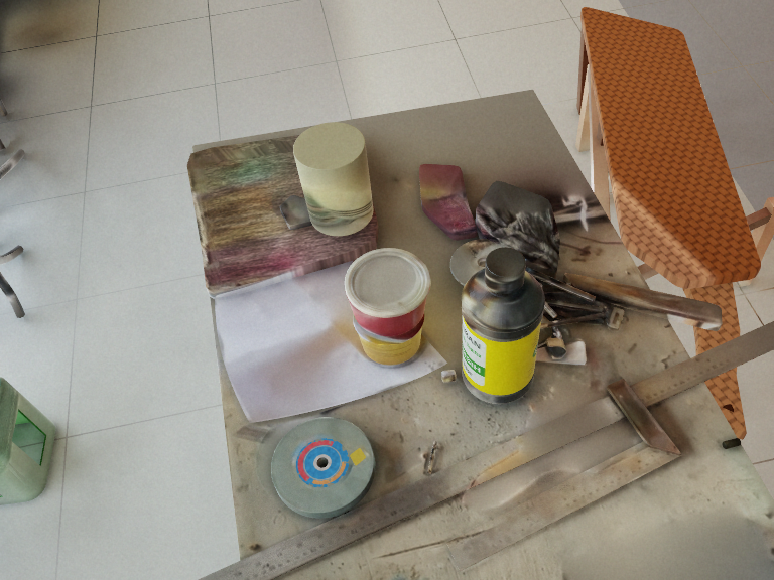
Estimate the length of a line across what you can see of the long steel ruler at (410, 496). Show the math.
Actual size ≈ 3.7 cm
Opposite edges: (406, 485), (418, 512)
Size in the image = sqrt((418 - 406)^2 + (512 - 485)^2) = 30 px
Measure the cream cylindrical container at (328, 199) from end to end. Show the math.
Actual size ≈ 16.5 cm
Opposite edges: (323, 123), (350, 233)
Size in the image = sqrt((350 - 323)^2 + (233 - 123)^2) = 113 px
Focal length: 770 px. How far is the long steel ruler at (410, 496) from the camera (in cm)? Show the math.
Distance from the camera = focal length * actual size / size in the image = 770 * 3.7 / 30 = 95.0 cm
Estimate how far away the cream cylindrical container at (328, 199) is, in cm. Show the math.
Distance from the camera = focal length * actual size / size in the image = 770 * 16.5 / 113 = 112.4 cm
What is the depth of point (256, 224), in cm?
120.8
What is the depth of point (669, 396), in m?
0.990
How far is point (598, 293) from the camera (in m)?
1.086
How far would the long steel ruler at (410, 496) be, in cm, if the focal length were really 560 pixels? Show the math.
Distance from the camera = focal length * actual size / size in the image = 560 * 3.7 / 30 = 69.1 cm
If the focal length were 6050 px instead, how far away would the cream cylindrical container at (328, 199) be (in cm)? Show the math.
Distance from the camera = focal length * actual size / size in the image = 6050 * 16.5 / 113 = 883.4 cm
